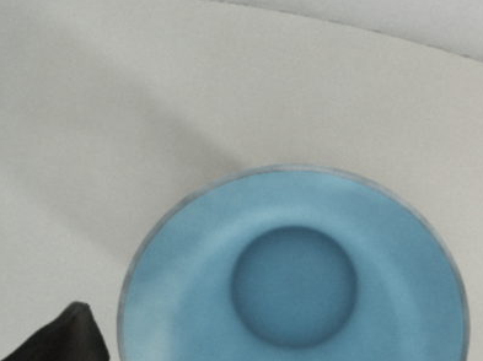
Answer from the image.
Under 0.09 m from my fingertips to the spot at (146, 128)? No
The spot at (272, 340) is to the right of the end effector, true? No
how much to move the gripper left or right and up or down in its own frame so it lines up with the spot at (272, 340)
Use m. Left by 0.013 m; down by 0.051 m
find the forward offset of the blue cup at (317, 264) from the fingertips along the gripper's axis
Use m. 0.066 m
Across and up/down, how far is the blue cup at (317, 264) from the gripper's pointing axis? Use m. Right by 0.006 m; down by 0.022 m
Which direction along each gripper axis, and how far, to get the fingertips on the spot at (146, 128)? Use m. Left by 0.070 m; up by 0.026 m; forward by 0.098 m
